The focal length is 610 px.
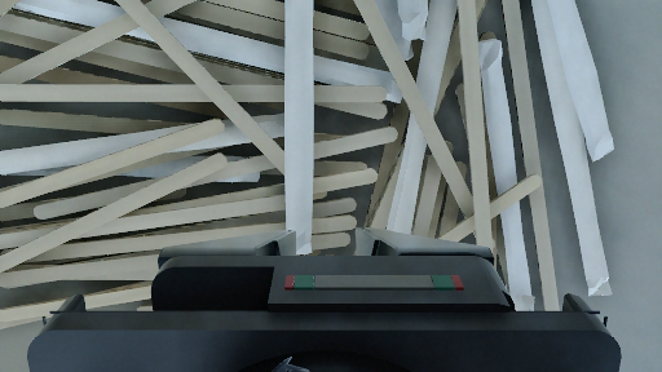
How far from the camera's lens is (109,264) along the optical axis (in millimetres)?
238

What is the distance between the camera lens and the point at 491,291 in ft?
0.37

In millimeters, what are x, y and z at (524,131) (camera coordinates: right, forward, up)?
(72, 228, 21)

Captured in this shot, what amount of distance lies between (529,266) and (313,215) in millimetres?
92

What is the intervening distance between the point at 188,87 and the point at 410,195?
0.292 feet

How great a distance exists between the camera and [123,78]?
0.722ft

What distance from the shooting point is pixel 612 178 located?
0.24 meters

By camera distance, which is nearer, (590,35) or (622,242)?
(590,35)

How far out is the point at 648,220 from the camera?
0.24 m

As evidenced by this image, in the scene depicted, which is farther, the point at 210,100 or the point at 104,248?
the point at 104,248

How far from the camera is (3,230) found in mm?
236

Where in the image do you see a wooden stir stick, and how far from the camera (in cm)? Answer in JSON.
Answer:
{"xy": [413, 100], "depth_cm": 21.2}

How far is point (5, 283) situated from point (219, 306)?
0.15m

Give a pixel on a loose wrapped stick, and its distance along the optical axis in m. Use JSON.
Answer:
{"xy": [578, 195], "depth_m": 0.232}

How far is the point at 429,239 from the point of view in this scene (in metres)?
0.15

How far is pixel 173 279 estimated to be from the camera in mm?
123

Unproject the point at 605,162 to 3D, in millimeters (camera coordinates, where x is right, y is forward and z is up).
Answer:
(106, 235, 9)

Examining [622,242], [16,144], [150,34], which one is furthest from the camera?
[622,242]

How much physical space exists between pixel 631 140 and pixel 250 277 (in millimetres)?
175

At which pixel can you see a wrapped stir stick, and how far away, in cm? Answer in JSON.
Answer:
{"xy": [296, 87], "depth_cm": 20.6}
